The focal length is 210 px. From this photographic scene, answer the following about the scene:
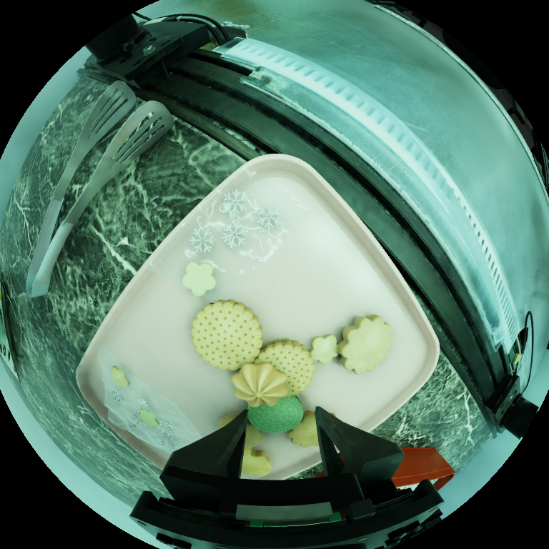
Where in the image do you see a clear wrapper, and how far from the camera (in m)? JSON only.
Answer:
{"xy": [206, 232], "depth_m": 0.112}

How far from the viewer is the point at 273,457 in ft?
0.453

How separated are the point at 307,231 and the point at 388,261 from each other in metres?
0.057

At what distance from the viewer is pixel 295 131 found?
0.133 metres

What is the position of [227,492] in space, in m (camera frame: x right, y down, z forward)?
(-0.015, 0.069, 0.037)

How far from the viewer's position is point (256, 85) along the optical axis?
0.118m

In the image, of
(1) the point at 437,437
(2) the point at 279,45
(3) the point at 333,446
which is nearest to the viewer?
(3) the point at 333,446

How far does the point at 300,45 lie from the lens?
114 millimetres

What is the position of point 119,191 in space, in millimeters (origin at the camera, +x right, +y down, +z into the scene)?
(-128, -68, 125)

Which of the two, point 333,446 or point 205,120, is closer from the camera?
point 333,446

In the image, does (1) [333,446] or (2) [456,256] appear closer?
(1) [333,446]

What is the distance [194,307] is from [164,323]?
28 millimetres

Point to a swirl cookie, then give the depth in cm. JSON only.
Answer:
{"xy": [270, 380], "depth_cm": 11.0}

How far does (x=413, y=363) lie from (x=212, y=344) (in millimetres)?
159

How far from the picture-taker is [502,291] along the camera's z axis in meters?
0.132

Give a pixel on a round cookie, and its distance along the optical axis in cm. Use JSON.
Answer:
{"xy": [226, 334], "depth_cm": 11.8}

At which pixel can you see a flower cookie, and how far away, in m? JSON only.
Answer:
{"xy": [366, 349], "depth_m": 0.120}

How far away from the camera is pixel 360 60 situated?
116 mm

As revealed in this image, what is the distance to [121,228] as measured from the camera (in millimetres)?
127

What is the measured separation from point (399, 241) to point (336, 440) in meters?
0.135

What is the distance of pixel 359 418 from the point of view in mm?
136
